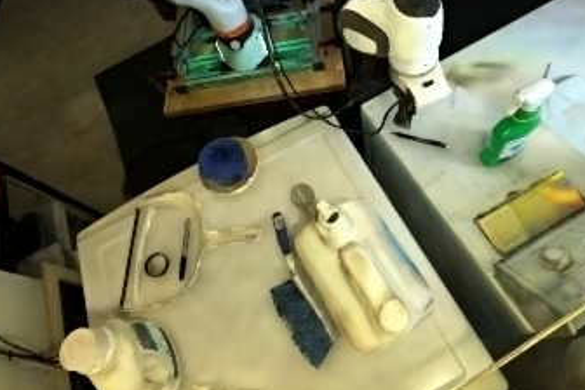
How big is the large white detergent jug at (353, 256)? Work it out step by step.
Real size ≈ 21.1 cm
Opposite edges: (320, 200), (402, 337)
Apparent size = √((402 - 320)² + (337 - 200)²) = 160 px
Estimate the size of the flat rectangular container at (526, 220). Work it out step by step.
Real size ≈ 21.7 cm
Opposite edges: (489, 238), (574, 187)
Apparent size = √((574 - 489)² + (238 - 187)²) = 99 px
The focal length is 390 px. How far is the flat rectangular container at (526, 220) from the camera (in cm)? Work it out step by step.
Depth = focal length · real size / apparent size = 390 · 21.7 / 99 = 85.5 cm
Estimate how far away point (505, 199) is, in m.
0.871
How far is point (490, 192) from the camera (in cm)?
88.2
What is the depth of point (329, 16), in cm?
136.9
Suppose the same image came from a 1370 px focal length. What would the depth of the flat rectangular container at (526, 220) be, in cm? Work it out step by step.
Depth = focal length · real size / apparent size = 1370 · 21.7 / 99 = 300.3 cm
